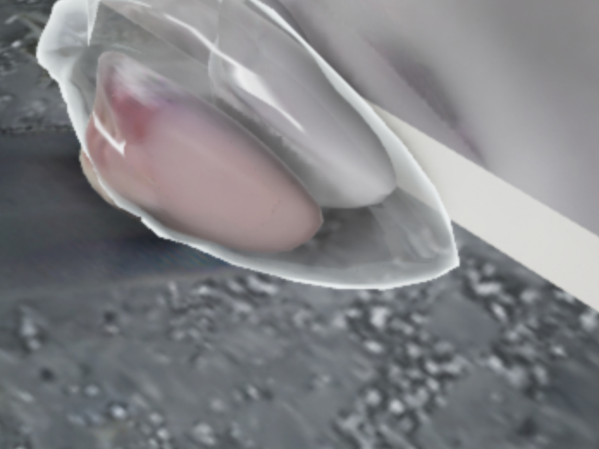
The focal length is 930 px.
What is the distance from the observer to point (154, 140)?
0.875ft

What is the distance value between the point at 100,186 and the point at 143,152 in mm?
22

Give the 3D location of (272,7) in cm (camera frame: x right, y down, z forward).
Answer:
(-0.8, -6.6, 28.3)

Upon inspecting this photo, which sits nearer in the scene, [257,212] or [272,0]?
[257,212]

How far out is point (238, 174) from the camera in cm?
25.9

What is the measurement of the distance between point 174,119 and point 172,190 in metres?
0.020

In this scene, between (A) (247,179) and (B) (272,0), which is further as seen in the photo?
(B) (272,0)

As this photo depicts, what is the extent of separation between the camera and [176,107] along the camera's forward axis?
10.50 inches

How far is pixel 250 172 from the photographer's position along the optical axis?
0.258 m

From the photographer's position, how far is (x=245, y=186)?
0.849ft

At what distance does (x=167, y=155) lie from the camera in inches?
10.47

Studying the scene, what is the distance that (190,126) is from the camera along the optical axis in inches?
10.34

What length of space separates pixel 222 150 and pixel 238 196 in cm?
1.4

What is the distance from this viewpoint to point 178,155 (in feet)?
0.866

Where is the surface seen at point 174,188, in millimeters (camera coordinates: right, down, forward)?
(-35, -10, 269)
